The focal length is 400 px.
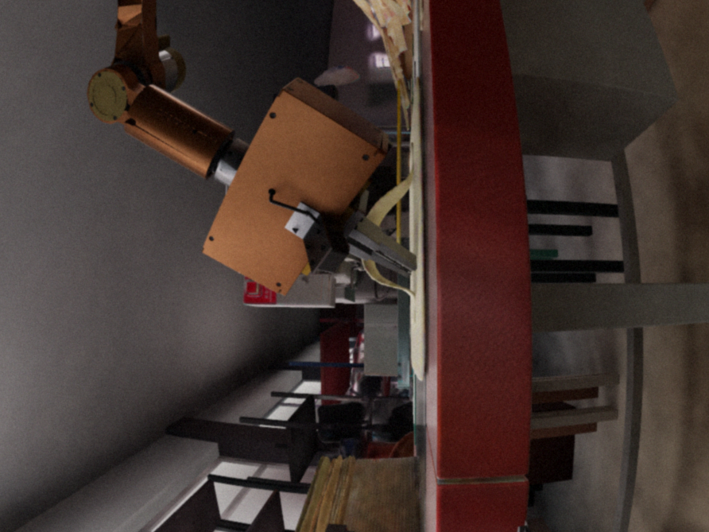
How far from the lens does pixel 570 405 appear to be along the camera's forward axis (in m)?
1.653

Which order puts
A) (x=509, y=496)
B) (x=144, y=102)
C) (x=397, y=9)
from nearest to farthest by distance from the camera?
(x=509, y=496)
(x=144, y=102)
(x=397, y=9)

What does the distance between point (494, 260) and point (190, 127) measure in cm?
22.7

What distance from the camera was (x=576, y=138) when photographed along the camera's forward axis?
2.693 feet

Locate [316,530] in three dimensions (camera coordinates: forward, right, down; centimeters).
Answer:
(34.3, -4.7, 26.8)

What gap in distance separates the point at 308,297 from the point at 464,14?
39.9cm

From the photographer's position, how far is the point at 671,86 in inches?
22.55

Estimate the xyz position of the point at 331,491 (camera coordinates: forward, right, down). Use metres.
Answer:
(0.416, -0.035, 0.264)

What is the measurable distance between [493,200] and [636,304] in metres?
0.294

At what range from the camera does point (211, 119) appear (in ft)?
0.898

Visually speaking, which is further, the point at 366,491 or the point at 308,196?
the point at 366,491

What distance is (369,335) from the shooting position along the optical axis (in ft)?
3.362

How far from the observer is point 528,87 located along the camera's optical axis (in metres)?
0.651

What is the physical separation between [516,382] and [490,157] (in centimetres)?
11.7

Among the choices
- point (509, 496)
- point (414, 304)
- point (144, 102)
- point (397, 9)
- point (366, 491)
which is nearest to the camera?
point (509, 496)

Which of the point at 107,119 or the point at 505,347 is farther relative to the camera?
the point at 107,119

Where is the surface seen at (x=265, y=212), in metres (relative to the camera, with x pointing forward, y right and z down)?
(0.291, -0.068, -0.040)

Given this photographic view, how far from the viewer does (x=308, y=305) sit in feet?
1.755

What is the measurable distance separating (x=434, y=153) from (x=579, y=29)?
721mm

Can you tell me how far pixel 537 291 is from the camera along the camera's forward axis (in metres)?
0.371

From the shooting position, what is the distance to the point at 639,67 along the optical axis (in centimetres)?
58.8

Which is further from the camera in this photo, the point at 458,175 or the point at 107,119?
the point at 107,119

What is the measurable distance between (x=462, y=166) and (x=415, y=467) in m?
0.384
